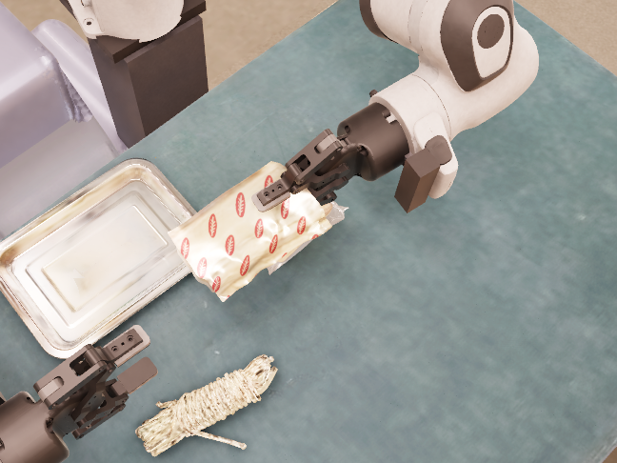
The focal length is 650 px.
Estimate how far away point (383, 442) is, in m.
0.767
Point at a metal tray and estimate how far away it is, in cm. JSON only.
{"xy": [58, 265], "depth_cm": 85.0}
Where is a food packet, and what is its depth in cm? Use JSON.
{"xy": [220, 242], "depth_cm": 67.6}
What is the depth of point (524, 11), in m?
1.020
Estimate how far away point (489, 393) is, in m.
0.790
